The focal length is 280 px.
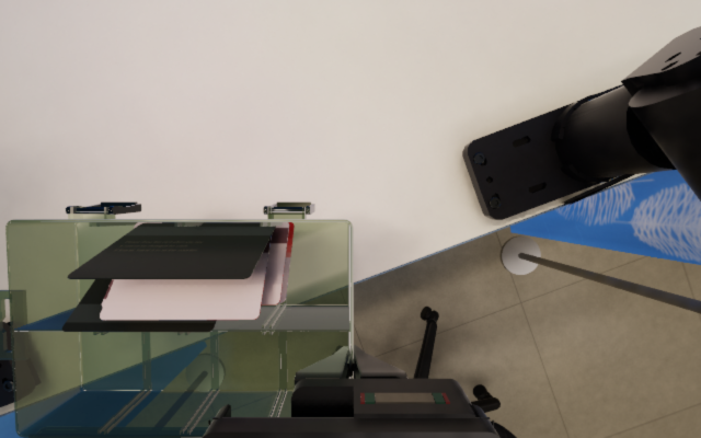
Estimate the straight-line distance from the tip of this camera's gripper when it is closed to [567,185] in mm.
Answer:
221

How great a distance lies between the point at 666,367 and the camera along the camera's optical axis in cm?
102.2

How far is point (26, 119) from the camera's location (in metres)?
0.24

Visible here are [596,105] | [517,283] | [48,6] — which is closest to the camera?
[596,105]

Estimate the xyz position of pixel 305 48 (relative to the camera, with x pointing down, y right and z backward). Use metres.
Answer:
(-0.149, -0.040, -0.242)

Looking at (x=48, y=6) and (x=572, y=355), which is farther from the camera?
(x=572, y=355)

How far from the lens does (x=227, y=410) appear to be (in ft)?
0.33

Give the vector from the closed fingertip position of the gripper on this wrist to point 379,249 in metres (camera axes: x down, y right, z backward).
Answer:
(-0.070, 0.026, -0.058)

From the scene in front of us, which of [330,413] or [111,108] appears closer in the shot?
[330,413]

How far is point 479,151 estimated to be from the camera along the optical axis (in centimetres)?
22.6

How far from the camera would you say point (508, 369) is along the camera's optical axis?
1019 mm

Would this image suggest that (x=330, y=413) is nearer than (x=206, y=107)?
Yes

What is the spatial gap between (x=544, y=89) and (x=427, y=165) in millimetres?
123

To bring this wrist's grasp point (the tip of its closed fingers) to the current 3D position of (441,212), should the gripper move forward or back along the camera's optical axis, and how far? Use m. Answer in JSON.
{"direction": "forward", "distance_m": 0.056}

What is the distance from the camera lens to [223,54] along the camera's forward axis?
0.793 feet

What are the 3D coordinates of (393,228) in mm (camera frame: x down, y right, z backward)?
(8, 39, -250)

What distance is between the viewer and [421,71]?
24.3 cm

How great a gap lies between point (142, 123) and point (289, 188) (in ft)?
0.47

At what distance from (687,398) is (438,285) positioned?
102.8 cm

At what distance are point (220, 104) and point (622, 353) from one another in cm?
148.7

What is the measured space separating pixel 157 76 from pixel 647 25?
1.423 ft

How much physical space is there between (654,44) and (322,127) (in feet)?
0.99

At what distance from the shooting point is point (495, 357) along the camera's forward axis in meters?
1.02

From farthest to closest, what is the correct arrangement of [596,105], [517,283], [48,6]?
[517,283], [48,6], [596,105]

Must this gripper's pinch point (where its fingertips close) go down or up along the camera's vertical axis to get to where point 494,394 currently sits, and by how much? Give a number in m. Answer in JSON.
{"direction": "down", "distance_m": 0.556}

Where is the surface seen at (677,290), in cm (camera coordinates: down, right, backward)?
(26.2, 119.6, -100.8)

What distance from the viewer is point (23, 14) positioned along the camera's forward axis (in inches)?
9.42
